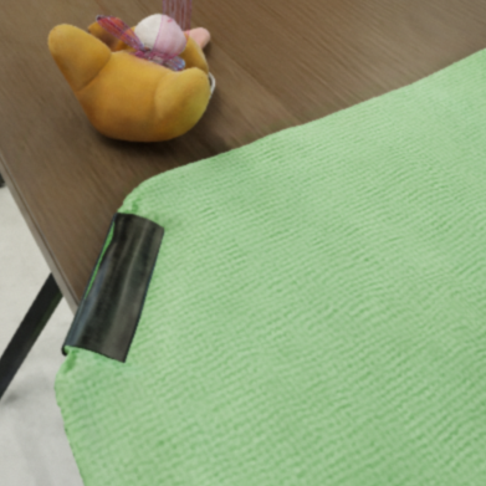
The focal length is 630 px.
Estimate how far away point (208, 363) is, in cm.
16.6
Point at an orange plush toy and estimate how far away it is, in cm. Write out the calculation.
Pixel: (142, 97)
Endpoints: (123, 22), (169, 139)
Apparent size = sqrt((169 - 123)^2 + (139 - 22)^2) = 126 px
Actual size ≈ 4.5 cm
Distance from the camera = focal length * actual size / apparent size = 630 * 4.5 / 126 = 22.5 cm
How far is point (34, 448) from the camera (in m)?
0.86
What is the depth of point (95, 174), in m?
0.22
